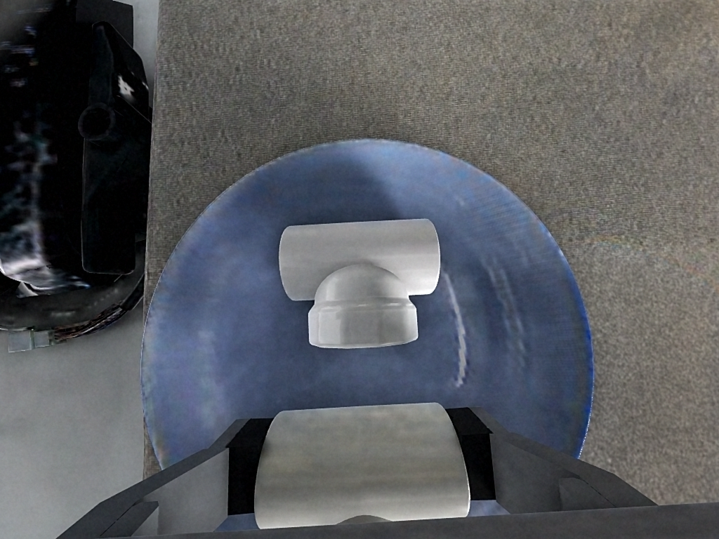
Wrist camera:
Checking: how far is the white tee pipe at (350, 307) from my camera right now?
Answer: 7.3 centimetres
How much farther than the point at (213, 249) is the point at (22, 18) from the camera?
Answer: 2.8 centimetres
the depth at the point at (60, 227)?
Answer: 12.7 centimetres
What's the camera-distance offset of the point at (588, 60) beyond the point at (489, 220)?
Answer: 2.8 centimetres
